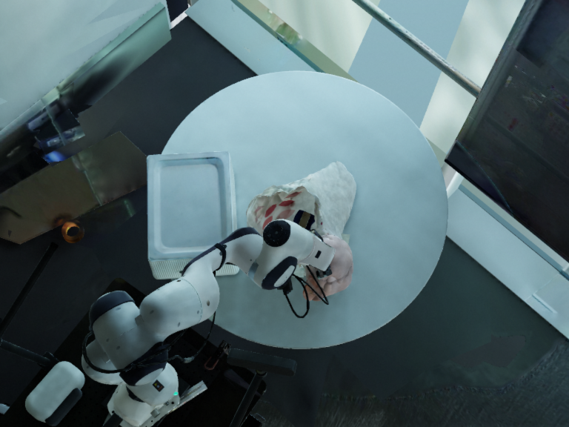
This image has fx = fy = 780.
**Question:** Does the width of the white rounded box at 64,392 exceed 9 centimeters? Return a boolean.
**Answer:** true

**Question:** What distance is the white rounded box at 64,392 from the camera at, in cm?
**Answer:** roughly 229 centimeters

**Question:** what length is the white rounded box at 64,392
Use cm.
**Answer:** roughly 18 centimeters

